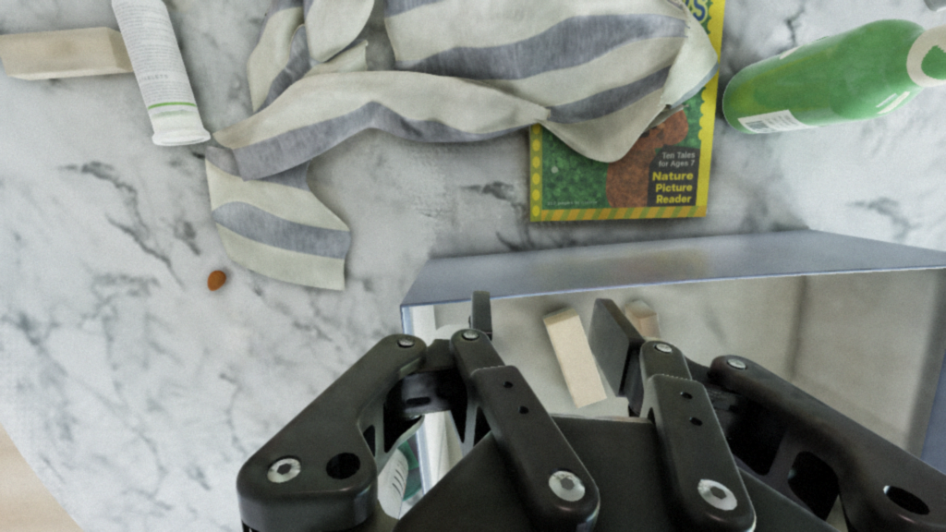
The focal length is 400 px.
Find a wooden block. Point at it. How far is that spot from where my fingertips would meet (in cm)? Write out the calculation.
Where the fingertips would meet: pixel (539, 314), depth ≈ 16.8 cm
Wooden block: pixel (589, 389), depth ≈ 31.4 cm
Ahead = object depth − fingertip depth = 31.4 − 16.8 = 14.6 cm
Right of the fingertips ≈ 6.4 cm
Down from the fingertips ≈ 7.6 cm
Total distance = √(ahead² + right² + down²) = √(14.6² + 6.4² + 7.6²) = 17.7 cm
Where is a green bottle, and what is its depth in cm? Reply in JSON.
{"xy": [875, 77], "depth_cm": 19.1}
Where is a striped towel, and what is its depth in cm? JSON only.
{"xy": [598, 88], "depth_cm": 26.1}
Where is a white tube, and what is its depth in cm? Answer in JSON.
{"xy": [165, 61], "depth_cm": 26.0}
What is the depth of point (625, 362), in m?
0.13
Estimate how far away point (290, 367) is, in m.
0.34
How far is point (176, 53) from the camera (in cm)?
26.7
